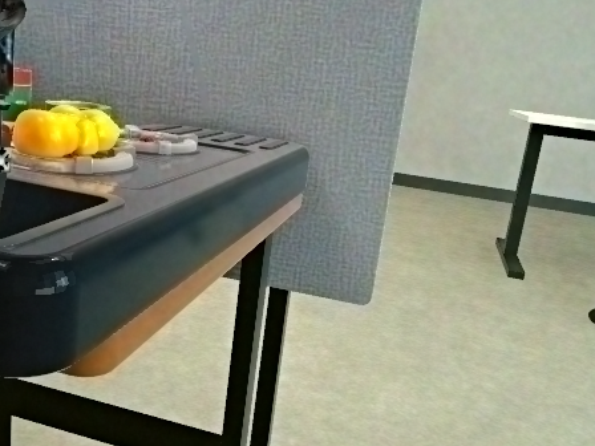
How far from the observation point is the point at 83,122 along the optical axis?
0.381 metres

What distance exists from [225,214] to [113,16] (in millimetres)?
398

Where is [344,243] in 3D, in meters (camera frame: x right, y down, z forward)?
(0.048, 0.022, 0.666)

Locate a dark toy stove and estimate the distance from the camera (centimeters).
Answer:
[185,209], 31.5 centimeters

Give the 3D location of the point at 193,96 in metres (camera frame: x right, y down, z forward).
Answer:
(-0.115, -0.138, 0.665)

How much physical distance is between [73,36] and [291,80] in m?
0.256

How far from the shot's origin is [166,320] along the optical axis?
1.040 ft

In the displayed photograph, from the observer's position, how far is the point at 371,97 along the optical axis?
62.9 centimetres

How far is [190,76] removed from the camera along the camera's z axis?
66.0 cm

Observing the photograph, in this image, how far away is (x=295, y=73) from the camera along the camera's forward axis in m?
0.638

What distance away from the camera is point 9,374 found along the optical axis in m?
0.209

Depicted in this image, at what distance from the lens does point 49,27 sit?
2.232 feet

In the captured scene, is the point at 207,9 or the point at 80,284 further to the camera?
the point at 207,9

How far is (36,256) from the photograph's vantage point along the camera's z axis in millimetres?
209

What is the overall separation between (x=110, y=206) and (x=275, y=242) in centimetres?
40.5

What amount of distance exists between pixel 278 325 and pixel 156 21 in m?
0.364

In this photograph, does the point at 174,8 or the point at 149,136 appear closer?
the point at 149,136

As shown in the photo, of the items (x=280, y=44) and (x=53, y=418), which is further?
(x=53, y=418)

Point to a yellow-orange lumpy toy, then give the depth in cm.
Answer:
(60, 136), 35.4 cm
